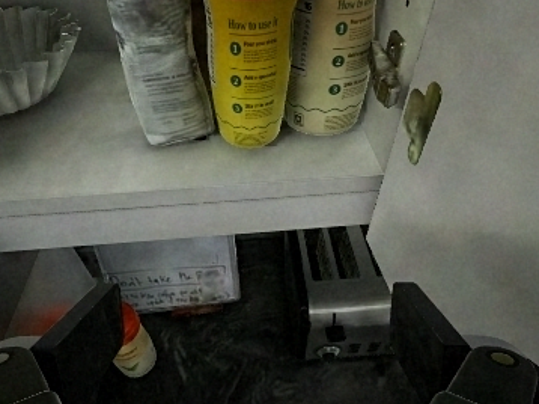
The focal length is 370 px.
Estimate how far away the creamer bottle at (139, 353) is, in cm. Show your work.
Real size ≈ 7.9 cm
Opposite edges: (123, 373), (151, 339)
Size in pixels = √((151 - 123)² + (373 - 339)²) = 44 px
Depth = focal length × real size / size in pixels = 370 × 7.9 / 44 = 66.4 cm
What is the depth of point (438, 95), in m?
0.22
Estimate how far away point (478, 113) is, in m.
0.19
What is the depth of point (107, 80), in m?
0.46
